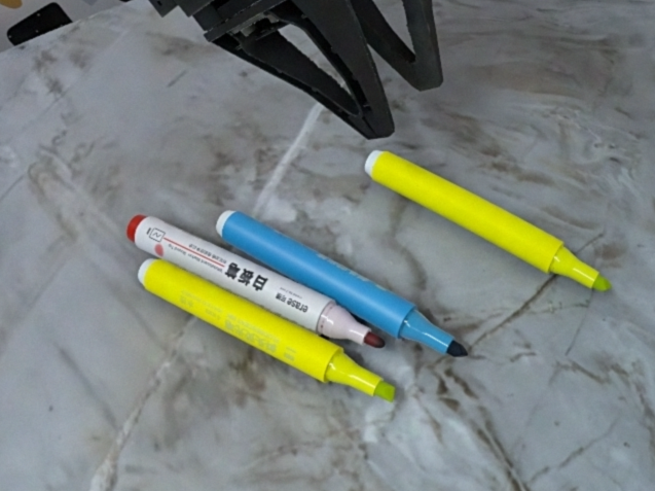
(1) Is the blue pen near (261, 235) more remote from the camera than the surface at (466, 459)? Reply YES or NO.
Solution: YES
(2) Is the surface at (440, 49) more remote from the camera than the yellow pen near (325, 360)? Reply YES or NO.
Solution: YES
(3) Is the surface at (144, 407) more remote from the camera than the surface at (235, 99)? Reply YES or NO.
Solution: NO
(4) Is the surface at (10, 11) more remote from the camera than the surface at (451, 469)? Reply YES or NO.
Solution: YES
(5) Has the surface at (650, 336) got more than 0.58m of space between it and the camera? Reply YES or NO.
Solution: NO
